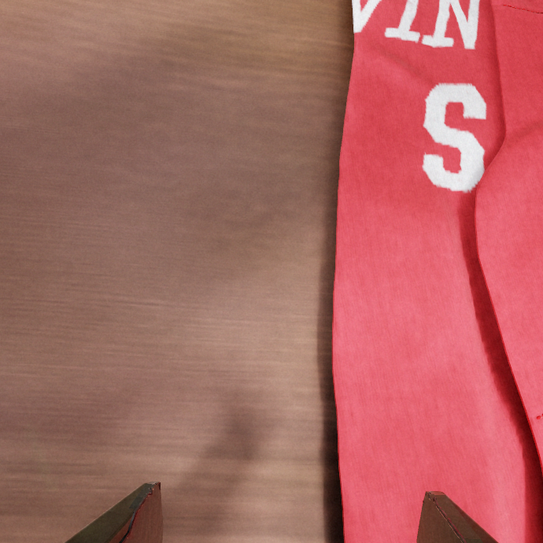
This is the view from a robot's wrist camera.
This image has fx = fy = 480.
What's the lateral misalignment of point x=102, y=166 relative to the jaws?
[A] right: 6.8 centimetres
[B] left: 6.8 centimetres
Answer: B
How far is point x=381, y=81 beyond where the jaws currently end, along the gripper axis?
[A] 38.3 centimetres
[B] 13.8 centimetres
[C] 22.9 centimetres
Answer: B
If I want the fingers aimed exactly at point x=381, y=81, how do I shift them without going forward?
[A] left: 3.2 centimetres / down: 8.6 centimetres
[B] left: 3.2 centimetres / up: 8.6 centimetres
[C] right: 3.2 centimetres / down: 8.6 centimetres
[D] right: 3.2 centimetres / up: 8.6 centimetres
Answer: D
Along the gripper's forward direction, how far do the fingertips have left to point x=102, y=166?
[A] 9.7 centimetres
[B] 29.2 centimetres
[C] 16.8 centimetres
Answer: A
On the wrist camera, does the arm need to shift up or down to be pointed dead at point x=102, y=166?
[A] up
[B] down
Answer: A
